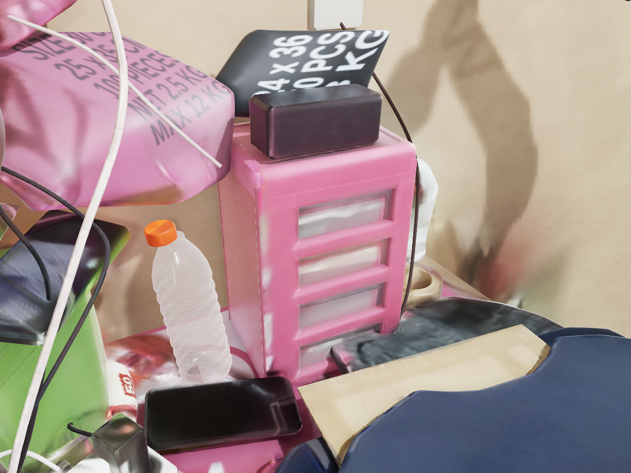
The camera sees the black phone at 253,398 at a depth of 58.1 centimetres.
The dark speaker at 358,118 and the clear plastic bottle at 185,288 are 24.3 centimetres apart.
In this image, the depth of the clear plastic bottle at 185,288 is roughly 54.2 centimetres.
